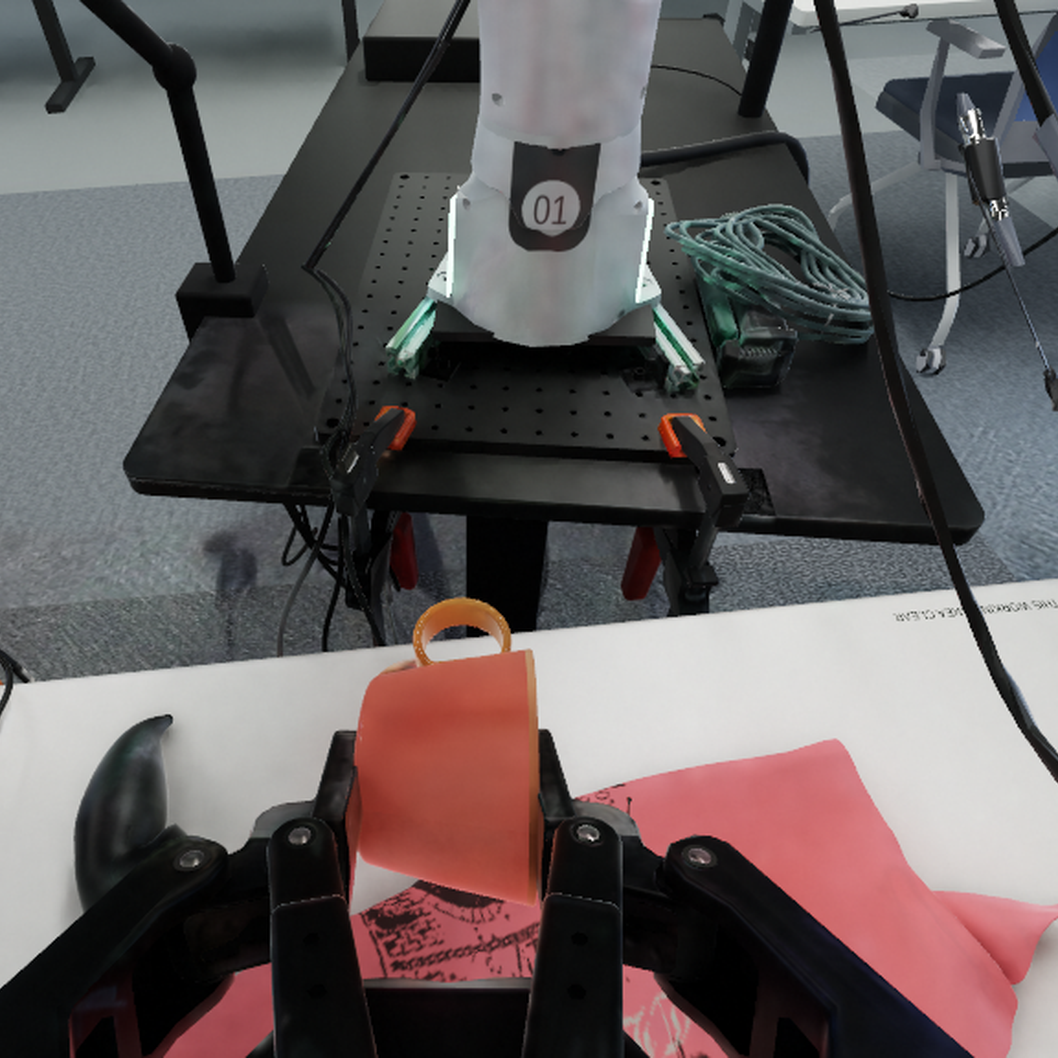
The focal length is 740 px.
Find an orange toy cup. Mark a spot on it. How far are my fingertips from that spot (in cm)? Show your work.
Where the fingertips would meet: pixel (440, 763), depth ≈ 18.2 cm
Orange toy cup: pixel (461, 768), depth ≈ 15.5 cm
Ahead = object depth - fingertip depth = 15.5 - 18.2 = -2.7 cm
Right of the fingertips ≈ 0.4 cm
Down from the fingertips ≈ -0.7 cm
Distance = √(ahead² + right² + down²) = √((-2.7)² + 0.4² + (-0.7)²) = 2.8 cm
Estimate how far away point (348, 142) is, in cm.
93.9
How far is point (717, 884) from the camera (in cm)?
12.2
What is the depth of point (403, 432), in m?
0.523
